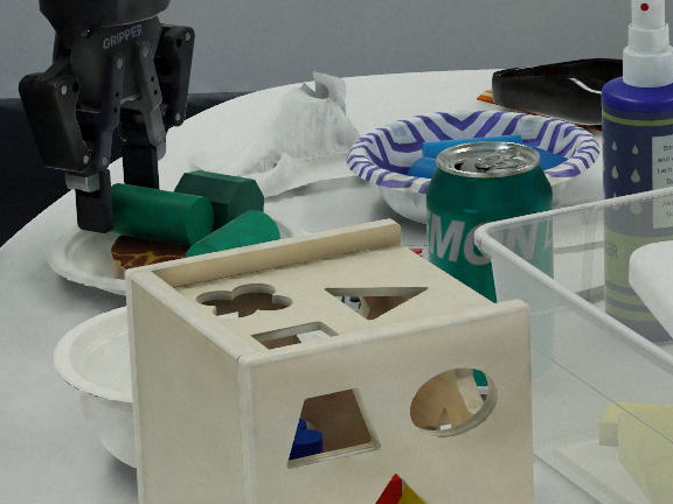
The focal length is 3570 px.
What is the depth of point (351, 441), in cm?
171.9
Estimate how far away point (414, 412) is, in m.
1.697
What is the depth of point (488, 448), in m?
1.596
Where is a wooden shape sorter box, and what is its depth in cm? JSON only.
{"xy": [352, 380], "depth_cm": 155.6}
